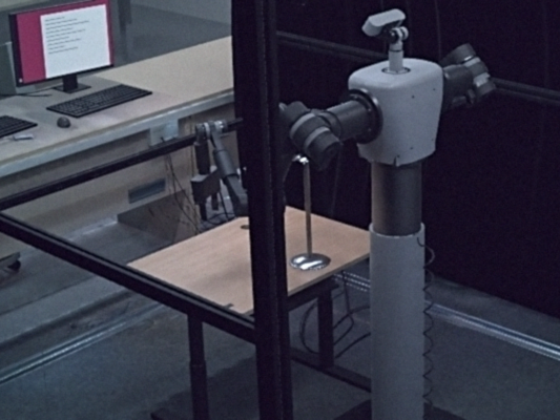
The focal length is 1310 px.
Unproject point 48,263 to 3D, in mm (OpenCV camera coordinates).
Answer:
(-1082, 248, 6158)

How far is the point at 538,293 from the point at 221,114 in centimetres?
173.3

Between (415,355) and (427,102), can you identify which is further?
(415,355)

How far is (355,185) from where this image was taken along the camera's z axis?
236.02 inches

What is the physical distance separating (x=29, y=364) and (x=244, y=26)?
2.76 meters

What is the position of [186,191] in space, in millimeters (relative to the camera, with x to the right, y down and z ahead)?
(-438, -86, 6153)

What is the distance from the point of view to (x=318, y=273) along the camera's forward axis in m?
4.49

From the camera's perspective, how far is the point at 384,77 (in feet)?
13.17

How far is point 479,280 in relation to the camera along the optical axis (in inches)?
222.10

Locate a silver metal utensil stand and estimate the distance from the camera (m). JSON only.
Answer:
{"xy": [301, 260], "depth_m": 4.558}

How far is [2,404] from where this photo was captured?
16.209ft

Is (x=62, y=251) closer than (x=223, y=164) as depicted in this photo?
Yes

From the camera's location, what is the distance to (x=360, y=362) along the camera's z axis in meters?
5.16

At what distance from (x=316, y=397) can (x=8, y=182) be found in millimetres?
1553

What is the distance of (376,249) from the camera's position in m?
4.25

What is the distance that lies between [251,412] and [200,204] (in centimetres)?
91.6

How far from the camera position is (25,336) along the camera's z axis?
5456 mm

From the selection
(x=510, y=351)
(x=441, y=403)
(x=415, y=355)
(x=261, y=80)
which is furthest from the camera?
(x=510, y=351)
